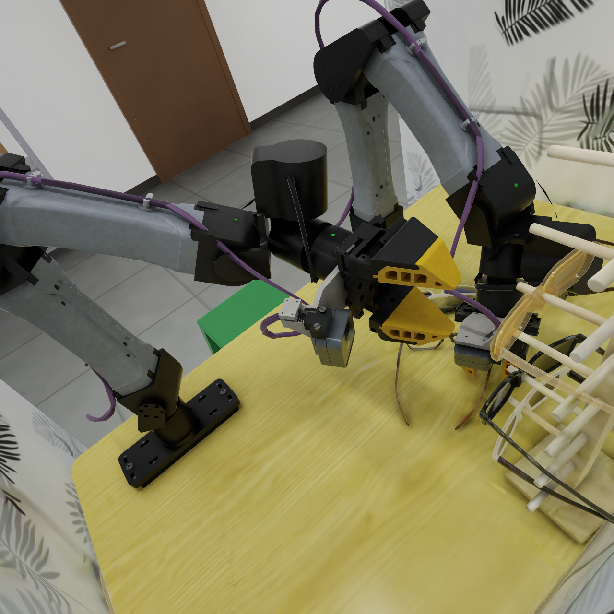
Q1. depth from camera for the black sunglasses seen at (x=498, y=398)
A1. Roughly 44.0 centimeters from the viewpoint.

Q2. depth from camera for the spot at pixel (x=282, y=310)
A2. Roughly 35.3 centimeters from the viewpoint.

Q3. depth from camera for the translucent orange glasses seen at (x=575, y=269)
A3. Roughly 36.8 centimeters from the viewpoint.

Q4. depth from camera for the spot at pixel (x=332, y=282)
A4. Roughly 37.3 centimeters from the viewpoint.

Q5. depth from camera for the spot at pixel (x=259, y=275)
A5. Roughly 41.1 centimeters from the viewpoint.

